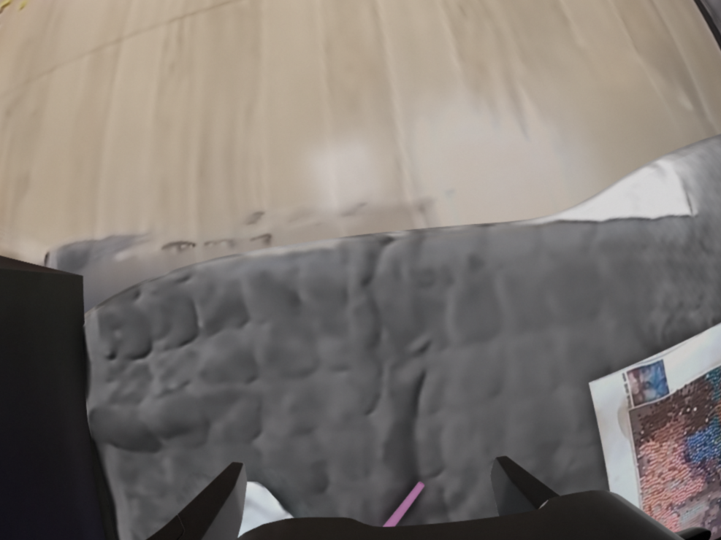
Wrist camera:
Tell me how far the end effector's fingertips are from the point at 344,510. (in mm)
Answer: Approx. 199 millimetres.
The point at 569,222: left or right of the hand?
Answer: Right.
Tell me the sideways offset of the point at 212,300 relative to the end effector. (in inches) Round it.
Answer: Left: 4 inches.
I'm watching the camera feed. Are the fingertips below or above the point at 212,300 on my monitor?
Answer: Below.
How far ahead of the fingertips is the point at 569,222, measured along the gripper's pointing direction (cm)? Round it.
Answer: Approx. 20 centimetres.
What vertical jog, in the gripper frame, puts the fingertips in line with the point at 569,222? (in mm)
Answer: Up: 49 millimetres.
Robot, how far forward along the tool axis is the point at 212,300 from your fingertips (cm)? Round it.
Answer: Approx. 21 centimetres.
